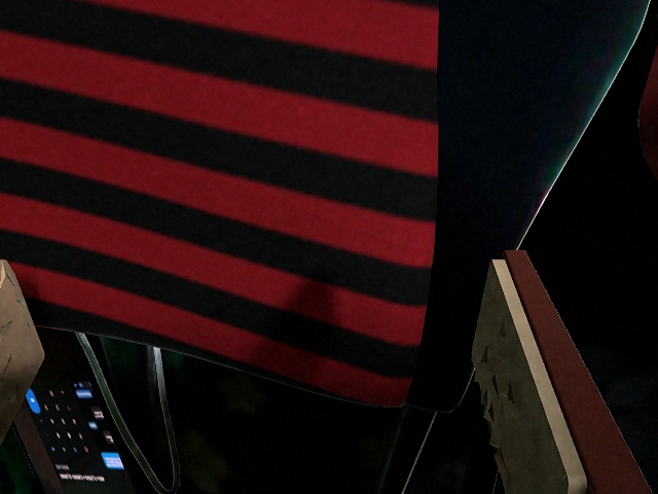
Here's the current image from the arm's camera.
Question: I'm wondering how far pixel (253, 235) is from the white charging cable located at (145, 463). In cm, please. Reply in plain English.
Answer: About 17 cm, straight-line.

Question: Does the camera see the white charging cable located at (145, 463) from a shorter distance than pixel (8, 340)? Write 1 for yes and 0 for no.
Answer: 0

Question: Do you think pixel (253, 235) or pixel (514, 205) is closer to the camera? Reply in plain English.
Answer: Pretty sure it's pixel (514, 205).

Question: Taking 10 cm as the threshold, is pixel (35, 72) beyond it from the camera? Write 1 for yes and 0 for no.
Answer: 1

